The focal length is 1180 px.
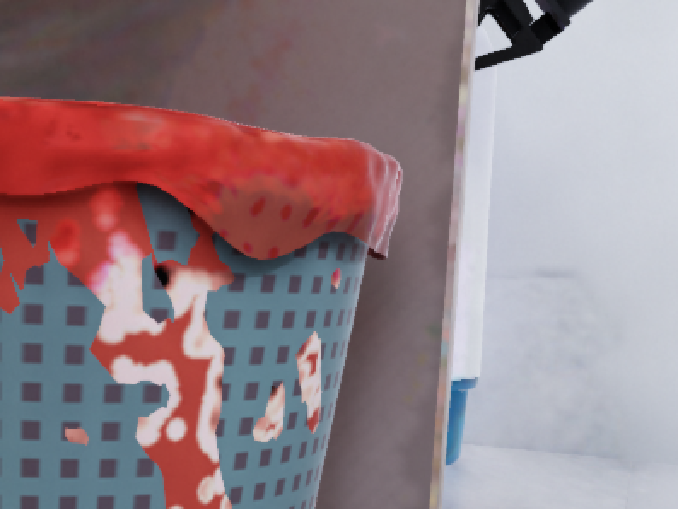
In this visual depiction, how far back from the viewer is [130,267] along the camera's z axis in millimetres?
388

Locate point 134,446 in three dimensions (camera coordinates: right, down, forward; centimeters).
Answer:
(-7.0, 6.6, 39.9)

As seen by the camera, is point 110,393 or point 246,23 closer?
point 110,393

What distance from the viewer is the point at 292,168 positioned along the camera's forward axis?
404mm

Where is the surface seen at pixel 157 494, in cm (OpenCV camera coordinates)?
(-6.3, 8.4, 40.6)

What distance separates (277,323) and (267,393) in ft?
0.09

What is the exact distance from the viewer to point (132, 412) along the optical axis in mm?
397

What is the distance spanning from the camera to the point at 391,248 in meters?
0.62

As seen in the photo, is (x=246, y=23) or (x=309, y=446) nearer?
(x=309, y=446)

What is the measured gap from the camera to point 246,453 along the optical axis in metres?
0.43

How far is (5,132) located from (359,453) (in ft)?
1.05

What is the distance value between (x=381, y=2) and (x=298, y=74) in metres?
0.06

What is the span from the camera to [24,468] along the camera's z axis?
39.1 centimetres

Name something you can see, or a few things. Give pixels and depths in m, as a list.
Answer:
- red-lined wastebin (81,292): 0.385 m

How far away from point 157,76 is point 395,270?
0.563 feet

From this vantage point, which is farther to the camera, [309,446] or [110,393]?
[309,446]

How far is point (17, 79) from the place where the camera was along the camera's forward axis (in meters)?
0.68

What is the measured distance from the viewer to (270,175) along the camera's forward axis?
397 millimetres
